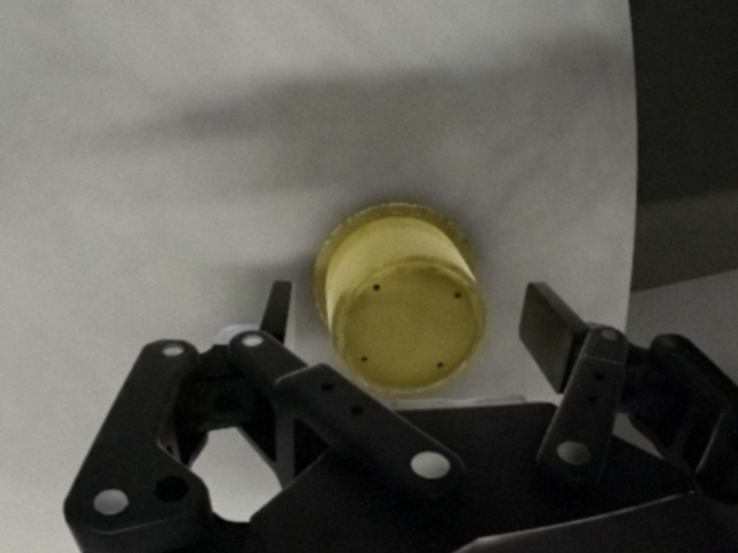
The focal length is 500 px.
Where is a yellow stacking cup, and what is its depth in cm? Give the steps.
Location: (378, 237)
Edge pixels: (365, 209), (437, 385)
Span in the image = √((437 - 365)² + (385 - 209)²) = 190 px
Real span ≈ 6.9 cm
Depth = focal length × real span / span in the image = 500 × 6.9 / 190 = 18.2 cm
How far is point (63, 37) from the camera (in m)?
0.17
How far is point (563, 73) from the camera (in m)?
0.18
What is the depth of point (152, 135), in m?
0.19
